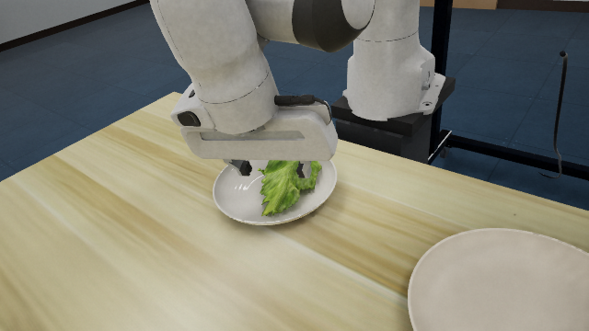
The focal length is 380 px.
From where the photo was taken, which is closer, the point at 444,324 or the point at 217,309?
the point at 444,324

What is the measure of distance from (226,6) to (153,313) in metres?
0.352

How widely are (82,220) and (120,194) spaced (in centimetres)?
7.0

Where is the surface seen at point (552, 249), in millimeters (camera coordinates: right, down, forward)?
(287, 94, 424)

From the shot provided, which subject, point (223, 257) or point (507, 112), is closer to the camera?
point (223, 257)

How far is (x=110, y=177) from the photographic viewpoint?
2.292ft

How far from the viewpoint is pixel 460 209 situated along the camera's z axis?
1.700 ft

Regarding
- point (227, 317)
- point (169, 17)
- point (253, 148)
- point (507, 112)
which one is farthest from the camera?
point (507, 112)

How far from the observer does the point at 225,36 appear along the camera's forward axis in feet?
1.157

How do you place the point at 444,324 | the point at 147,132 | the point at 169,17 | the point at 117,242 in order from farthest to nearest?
the point at 147,132 → the point at 117,242 → the point at 444,324 → the point at 169,17

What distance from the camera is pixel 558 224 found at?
1.557 ft

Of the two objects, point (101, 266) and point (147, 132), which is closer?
point (101, 266)

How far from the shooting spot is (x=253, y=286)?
1.516ft

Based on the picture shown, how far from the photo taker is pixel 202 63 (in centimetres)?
36.6

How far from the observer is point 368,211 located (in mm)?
538

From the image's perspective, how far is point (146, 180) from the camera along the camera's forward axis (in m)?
0.675

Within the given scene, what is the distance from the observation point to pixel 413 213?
0.523 metres

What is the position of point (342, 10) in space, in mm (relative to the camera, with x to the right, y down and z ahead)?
(44, -141, 346)

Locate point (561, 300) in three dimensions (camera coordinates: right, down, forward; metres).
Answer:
(0.274, 0.138, 0.390)

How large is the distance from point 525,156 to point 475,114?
59.7cm

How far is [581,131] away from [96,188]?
202.7 centimetres

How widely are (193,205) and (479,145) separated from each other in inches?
52.84

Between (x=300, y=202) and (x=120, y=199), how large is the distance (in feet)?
1.027
